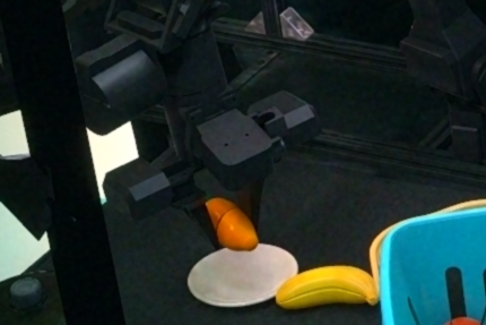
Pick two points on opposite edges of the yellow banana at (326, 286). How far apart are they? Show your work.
Physical size: about 3.1 cm
Edges: (325, 267), (327, 303)
Size in pixels = sqrt((327 - 325)^2 + (303 - 267)^2) = 36 px
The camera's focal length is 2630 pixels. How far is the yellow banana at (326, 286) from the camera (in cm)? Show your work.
Depth = focal length * physical size / size in pixels = 2630 * 3.1 / 36 = 226.5 cm
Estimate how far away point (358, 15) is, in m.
2.688
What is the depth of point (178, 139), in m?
2.201
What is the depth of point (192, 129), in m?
2.174
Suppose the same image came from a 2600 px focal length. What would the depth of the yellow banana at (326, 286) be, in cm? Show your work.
Depth = focal length * physical size / size in pixels = 2600 * 3.1 / 36 = 223.9 cm
